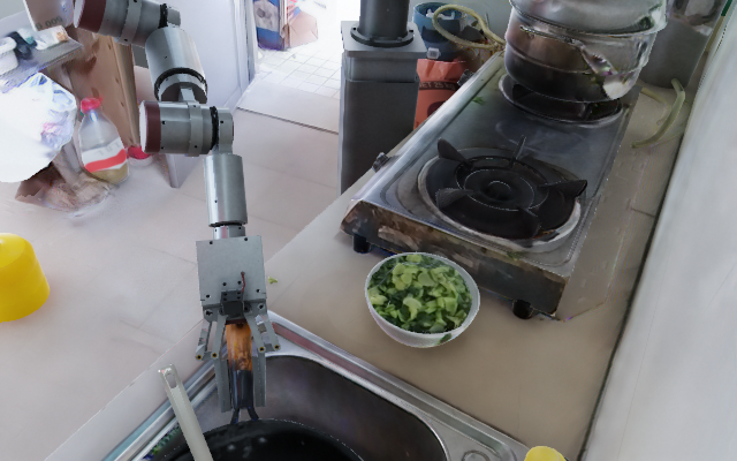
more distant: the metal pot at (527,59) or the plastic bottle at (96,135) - The plastic bottle
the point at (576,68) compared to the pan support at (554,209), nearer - The pan support at (554,209)
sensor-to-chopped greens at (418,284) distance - 758 millimetres
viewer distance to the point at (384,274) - 798 millimetres
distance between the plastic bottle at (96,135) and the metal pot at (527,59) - 1588 millimetres
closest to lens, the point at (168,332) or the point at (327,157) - The point at (168,332)
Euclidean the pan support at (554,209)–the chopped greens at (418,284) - 263 millimetres
